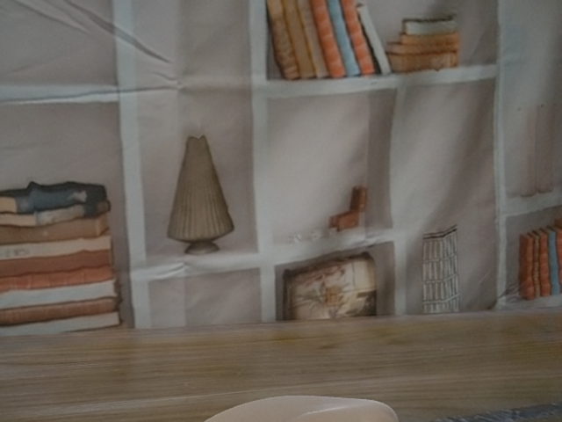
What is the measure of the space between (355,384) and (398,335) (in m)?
0.157

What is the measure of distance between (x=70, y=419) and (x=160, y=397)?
2.90 inches

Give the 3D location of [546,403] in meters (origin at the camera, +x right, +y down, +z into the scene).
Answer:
(0.243, 0.176, 0.492)

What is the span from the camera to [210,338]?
0.602 m

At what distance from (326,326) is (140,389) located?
10.27 inches

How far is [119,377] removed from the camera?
1.615 feet

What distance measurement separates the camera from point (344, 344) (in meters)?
0.608

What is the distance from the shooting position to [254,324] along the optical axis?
2.142 ft

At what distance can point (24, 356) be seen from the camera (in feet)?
1.721

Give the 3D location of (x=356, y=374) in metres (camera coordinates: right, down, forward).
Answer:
(0.074, 0.161, 0.529)

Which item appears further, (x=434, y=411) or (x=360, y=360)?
(x=360, y=360)

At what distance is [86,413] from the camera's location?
1.400 ft

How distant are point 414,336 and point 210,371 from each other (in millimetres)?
263

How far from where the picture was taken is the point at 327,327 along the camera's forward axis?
2.164 feet

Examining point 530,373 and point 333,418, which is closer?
point 333,418

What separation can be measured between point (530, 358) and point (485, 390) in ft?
0.403

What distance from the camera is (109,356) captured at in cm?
53.7

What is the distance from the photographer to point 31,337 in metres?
0.573

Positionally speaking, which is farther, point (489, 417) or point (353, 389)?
point (353, 389)

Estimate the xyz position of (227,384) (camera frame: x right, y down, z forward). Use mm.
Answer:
(-49, 158, 492)

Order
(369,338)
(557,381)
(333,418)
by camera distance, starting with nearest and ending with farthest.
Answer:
(333,418)
(557,381)
(369,338)

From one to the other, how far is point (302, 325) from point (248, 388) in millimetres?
183

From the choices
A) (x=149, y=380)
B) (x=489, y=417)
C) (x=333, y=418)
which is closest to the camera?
(x=333, y=418)
